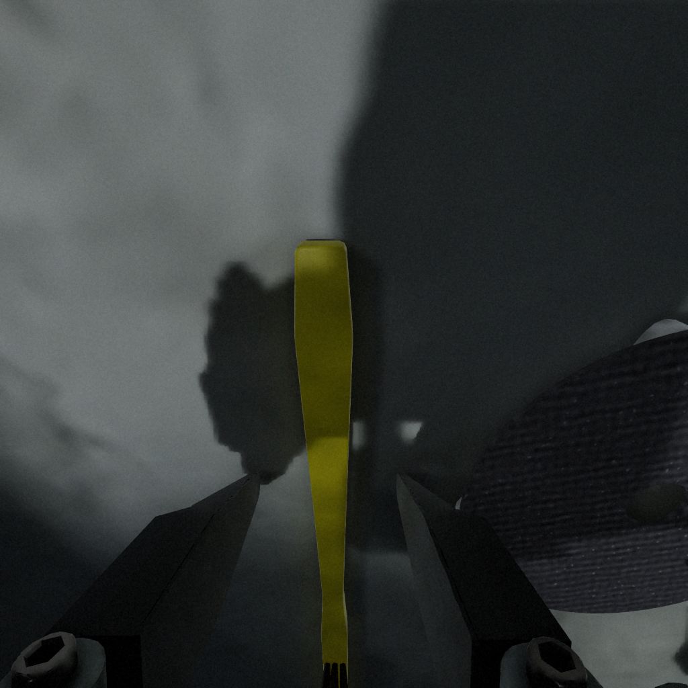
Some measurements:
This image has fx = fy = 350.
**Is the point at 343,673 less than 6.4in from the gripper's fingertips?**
yes

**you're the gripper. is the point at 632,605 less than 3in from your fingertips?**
no

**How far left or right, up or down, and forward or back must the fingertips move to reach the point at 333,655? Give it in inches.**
Approximately 0.0in right, 3.3in down and 1.1in forward.

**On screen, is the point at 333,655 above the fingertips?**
No.

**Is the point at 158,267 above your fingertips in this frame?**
Yes.

